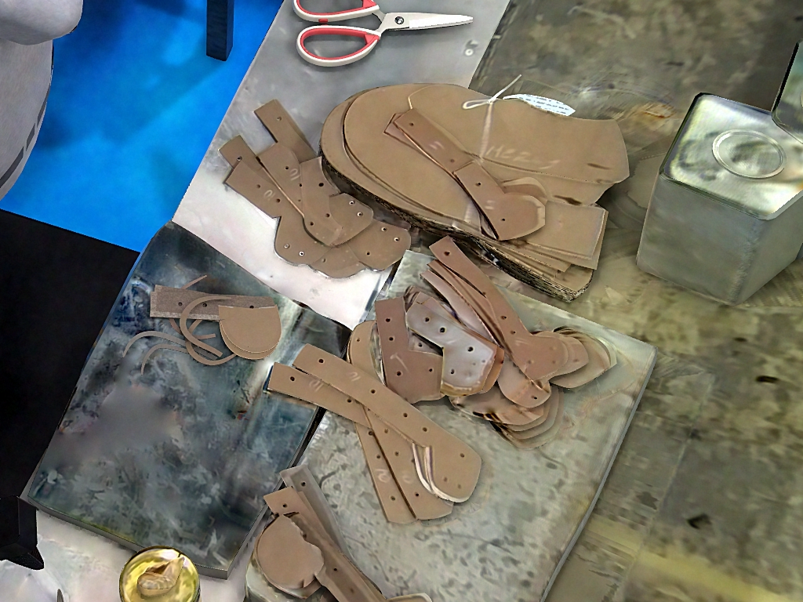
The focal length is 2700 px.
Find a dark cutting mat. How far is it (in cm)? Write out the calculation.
Position in the image: (172, 420)
Edges: (122, 545), (256, 277)
Size in pixels = √((256 − 122)² + (545 − 277)²) = 300 px
Actual size ≈ 34.8 cm
Depth = focal length × actual size / size in pixels = 2700 × 34.8 / 300 = 313.2 cm
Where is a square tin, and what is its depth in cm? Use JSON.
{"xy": [737, 248], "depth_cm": 298.5}
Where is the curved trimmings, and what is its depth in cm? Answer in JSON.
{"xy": [194, 339], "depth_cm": 299.5}
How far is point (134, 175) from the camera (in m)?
3.963
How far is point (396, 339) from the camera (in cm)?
300.0
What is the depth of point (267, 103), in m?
3.172
